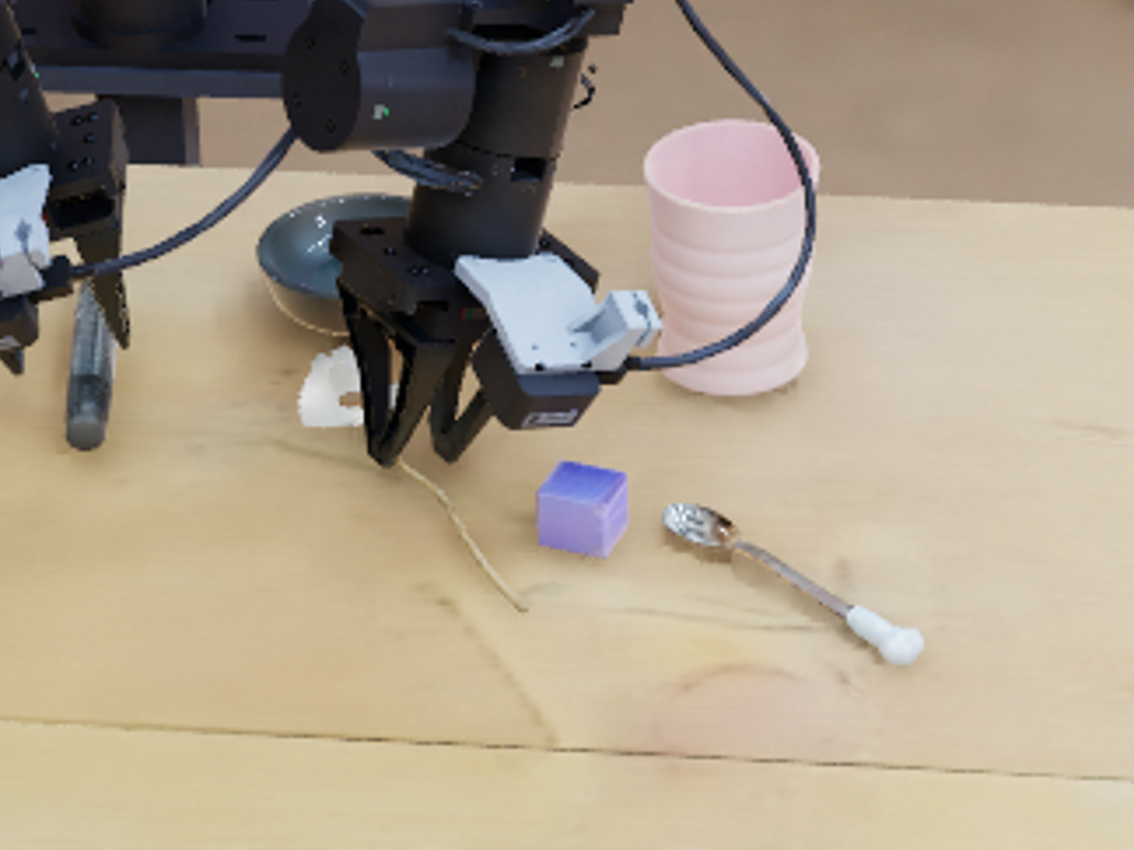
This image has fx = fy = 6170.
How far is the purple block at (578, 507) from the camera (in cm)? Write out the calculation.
True size ≈ 4.0 cm
Edges: (535, 499), (625, 517)
Apparent size = √((625 - 535)² + (517 - 499)²) = 92 px
Depth = focal length × true size / apparent size = 6170 × 4.0 / 92 = 268.3 cm
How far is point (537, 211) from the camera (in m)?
2.608
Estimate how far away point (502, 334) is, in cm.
256.0
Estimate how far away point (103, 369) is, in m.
2.712
